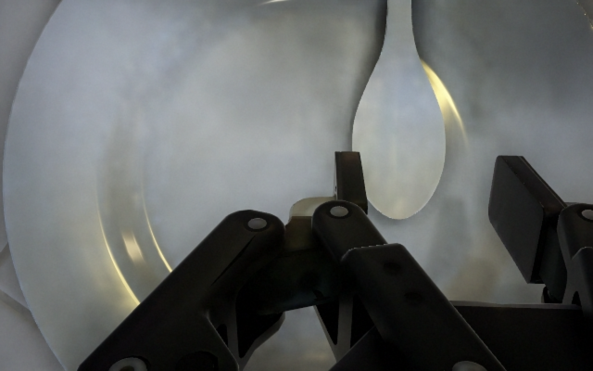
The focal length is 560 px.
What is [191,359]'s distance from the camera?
8.3 centimetres

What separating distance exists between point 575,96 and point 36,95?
0.604ft

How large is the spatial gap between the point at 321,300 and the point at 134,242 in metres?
0.092

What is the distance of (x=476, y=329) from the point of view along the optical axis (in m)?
0.094

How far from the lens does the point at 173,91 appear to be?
0.671 ft

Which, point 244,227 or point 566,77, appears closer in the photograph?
point 244,227

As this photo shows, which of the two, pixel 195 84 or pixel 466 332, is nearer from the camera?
pixel 466 332

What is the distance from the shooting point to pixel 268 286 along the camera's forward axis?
0.122 m

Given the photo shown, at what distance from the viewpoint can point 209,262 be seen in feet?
0.351

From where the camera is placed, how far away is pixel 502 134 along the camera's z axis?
198 mm

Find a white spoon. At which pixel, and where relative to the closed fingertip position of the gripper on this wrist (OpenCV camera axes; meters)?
[408, 168], offset (0.001, -0.005, 0.027)

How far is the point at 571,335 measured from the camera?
0.303ft

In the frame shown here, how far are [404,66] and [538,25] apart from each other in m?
0.048

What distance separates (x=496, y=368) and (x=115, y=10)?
0.173 metres

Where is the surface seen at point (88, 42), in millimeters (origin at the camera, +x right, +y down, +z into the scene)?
(-72, -50, 193)

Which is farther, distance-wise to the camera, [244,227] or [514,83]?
[514,83]

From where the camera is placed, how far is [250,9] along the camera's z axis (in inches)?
8.12

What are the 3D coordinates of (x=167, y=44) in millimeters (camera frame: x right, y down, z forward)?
(-47, -51, 201)
